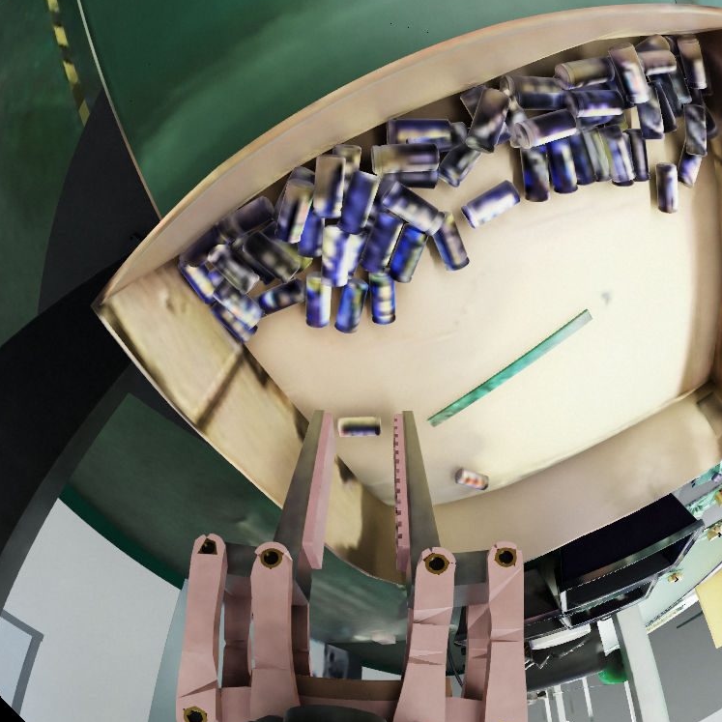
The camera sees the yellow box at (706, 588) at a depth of 525 millimetres.
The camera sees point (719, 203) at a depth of 84 millimetres.
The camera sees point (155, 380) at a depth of 92 millimetres.
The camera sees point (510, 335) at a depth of 129 millimetres.
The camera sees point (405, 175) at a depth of 91 millimetres.
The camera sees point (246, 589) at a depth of 88 millimetres.
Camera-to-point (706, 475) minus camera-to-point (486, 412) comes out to 34 millimetres.
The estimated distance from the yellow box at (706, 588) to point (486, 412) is 1184 millimetres.
